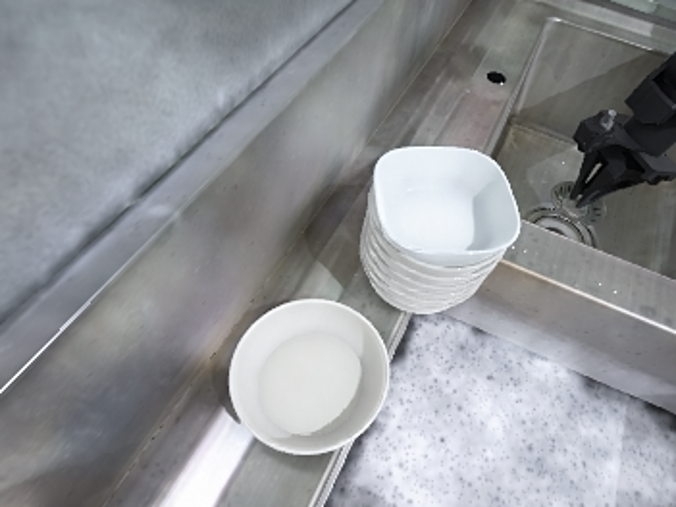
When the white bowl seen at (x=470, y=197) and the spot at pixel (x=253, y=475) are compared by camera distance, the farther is the white bowl seen at (x=470, y=197).
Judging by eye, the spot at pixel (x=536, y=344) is 37.1 cm from the camera.
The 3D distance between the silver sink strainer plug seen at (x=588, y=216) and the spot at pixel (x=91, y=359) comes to 56.6 cm.
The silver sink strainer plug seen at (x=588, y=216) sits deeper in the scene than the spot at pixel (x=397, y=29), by 15.8 cm.
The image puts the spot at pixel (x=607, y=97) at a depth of 58.7 cm.
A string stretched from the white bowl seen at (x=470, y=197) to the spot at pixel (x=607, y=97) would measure 50.6 cm.
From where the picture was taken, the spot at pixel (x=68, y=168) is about 15.5 cm away.
